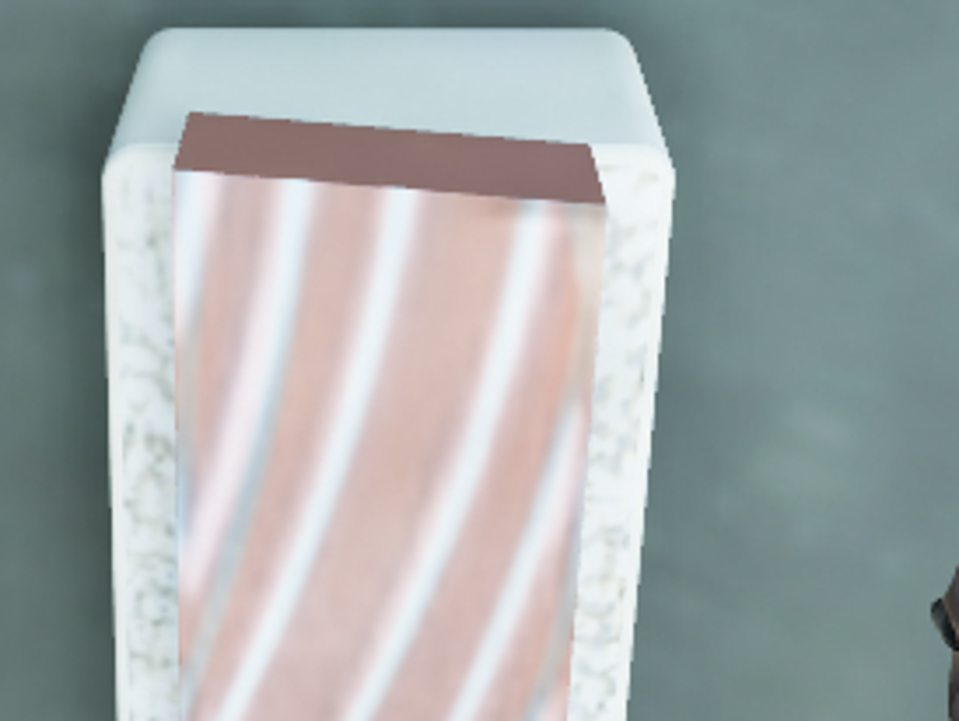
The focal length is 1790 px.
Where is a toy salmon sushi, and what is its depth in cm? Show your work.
Position in the image: (428, 628)
Opposite edges: (175, 502), (584, 502)
Apparent size = 584 - 175 = 409 px
Physical size ~ 2.5 cm
Distance from the camera = focal length * physical size / apparent size = 1790 * 2.5 / 409 = 10.9 cm
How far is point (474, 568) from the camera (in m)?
0.110
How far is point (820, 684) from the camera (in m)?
0.156
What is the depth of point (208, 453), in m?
0.106
